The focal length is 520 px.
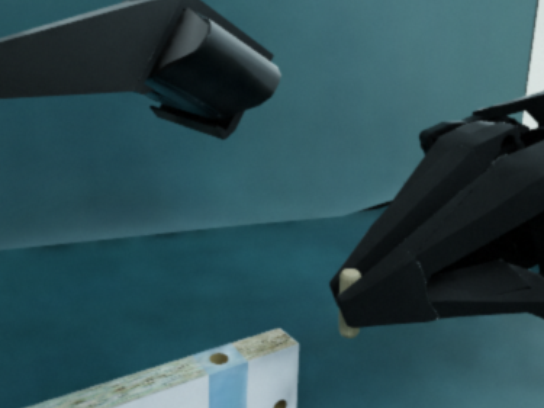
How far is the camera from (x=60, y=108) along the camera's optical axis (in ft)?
1.512

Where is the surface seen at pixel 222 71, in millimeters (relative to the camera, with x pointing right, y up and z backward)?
(-12, 33, -130)

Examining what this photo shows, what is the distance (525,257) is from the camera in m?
0.216

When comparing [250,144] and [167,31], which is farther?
[250,144]

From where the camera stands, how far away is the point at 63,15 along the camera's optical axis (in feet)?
1.451

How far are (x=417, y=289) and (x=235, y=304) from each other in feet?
0.705

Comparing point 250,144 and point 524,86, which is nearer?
point 250,144

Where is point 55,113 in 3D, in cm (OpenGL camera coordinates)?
(-19.1, 8.0, -46.1)

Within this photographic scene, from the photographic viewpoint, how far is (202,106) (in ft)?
0.486

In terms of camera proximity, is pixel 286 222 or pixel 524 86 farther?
pixel 524 86

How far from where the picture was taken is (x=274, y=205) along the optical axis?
1.797 feet

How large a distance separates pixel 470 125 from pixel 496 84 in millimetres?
474

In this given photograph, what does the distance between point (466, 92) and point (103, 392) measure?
1.827ft

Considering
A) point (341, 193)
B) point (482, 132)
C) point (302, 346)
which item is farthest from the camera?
point (341, 193)

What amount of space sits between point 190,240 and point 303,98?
189mm

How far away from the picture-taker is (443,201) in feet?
0.636

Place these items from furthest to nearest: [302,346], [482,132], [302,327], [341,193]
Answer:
[341,193] > [302,327] > [302,346] > [482,132]

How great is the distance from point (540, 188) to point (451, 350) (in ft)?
0.630

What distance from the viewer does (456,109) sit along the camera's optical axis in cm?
61.6

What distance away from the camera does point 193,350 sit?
313mm

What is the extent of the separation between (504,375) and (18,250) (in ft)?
1.276

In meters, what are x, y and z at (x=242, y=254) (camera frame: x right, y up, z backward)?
(-0.025, -0.044, -0.458)

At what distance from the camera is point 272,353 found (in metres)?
0.213
